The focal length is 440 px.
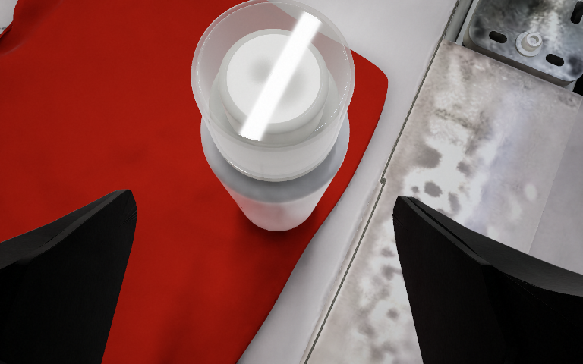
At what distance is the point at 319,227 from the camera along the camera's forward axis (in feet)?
0.830

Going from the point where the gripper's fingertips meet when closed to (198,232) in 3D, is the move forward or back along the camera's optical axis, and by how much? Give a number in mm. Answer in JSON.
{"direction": "forward", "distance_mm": 95}

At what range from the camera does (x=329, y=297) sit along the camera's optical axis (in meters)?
0.242

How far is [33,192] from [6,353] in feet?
0.625

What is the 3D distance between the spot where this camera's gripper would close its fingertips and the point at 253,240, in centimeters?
10.1

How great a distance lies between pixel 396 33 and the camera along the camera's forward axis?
10.80 inches

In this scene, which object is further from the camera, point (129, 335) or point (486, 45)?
point (486, 45)

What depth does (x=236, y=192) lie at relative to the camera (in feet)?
0.412

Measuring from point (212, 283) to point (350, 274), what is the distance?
0.246ft

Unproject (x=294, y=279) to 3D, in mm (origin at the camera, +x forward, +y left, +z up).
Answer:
(248, -1, -55)

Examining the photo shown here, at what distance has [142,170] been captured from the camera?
0.249 m

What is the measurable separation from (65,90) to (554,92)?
0.936 ft

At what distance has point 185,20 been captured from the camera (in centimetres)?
26.1

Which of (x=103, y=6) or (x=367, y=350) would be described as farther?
(x=103, y=6)

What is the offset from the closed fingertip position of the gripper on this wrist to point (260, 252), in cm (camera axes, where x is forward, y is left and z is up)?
(9.4, 0.8, -3.6)

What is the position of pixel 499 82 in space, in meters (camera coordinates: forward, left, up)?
(0.264, -0.124, 0.060)

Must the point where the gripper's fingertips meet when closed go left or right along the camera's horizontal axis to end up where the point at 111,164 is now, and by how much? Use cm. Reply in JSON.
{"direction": "left", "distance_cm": 9.2}

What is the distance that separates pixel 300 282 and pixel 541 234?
0.138 m

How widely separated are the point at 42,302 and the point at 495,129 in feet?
0.806

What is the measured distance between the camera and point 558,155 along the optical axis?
0.840ft

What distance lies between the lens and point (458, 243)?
0.102 meters

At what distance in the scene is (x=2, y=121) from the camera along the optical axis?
247 mm

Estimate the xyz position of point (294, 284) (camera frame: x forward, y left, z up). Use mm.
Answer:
(247, -1, -58)

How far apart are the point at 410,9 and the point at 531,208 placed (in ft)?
0.462

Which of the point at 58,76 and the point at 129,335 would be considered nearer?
the point at 129,335
